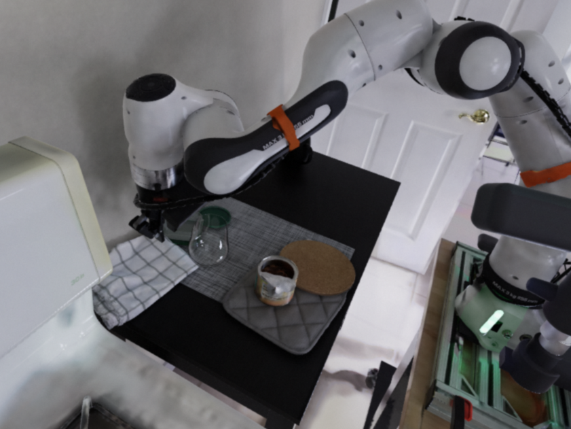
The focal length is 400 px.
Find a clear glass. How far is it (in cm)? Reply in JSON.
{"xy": [201, 249], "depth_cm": 84.7}
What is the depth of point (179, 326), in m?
0.76
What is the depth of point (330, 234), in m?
1.07
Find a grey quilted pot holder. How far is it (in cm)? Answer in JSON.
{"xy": [304, 323], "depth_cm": 80.3}
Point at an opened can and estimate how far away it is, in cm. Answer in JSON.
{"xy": [273, 286], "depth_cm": 78.9}
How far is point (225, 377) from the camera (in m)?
0.70
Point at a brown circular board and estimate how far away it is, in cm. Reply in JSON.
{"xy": [327, 279], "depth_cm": 90.7}
